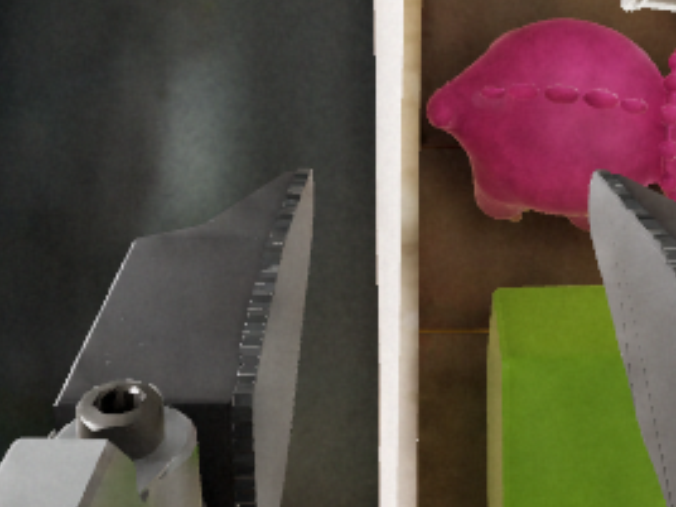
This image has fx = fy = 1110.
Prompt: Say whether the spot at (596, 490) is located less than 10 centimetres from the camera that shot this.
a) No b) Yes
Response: a

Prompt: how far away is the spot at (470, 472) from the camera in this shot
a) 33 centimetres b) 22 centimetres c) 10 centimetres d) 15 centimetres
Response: b

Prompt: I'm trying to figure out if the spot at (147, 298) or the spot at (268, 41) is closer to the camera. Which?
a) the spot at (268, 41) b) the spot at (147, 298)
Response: b

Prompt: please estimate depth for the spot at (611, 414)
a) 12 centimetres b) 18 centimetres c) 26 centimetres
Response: b

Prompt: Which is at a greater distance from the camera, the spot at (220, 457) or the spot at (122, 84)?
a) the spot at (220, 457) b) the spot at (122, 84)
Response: b

